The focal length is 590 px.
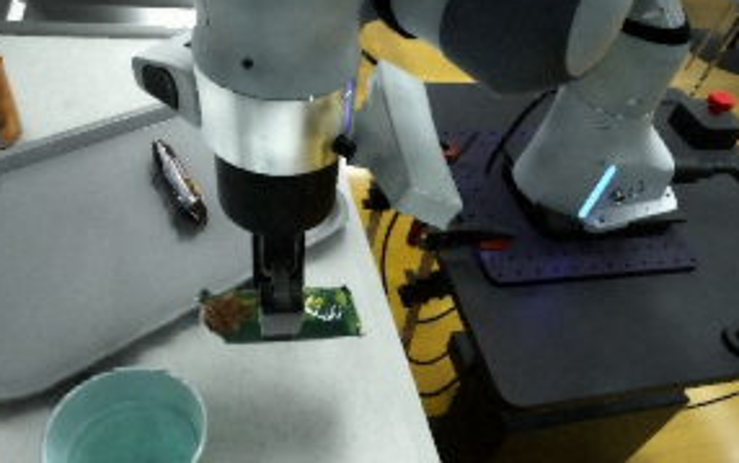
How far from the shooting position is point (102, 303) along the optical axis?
0.550 metres

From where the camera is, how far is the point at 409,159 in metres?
0.339

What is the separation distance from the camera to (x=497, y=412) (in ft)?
3.060

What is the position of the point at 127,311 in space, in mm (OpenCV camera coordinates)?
(-224, 75, 548)

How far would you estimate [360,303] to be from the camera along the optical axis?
0.600m

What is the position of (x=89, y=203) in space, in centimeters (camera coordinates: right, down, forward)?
(-29.9, -2.9, 64.2)

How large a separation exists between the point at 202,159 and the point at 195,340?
264 millimetres

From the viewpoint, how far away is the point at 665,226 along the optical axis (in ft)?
2.558

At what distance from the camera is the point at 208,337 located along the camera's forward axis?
0.544 m

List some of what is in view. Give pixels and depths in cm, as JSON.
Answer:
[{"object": "dark wrapped snack bar", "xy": [182, 203], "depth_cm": 62.9}, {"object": "green plastic cup", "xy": [125, 443], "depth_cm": 41.4}]

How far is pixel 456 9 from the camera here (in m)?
0.273

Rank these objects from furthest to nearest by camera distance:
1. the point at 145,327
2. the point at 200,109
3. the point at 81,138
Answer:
the point at 81,138
the point at 145,327
the point at 200,109

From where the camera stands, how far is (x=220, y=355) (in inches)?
20.93

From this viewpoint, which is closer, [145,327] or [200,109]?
[200,109]

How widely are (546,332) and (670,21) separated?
346 mm

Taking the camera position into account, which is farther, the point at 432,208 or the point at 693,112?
the point at 693,112

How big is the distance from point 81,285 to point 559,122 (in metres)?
0.550

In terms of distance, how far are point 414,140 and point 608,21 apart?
126mm
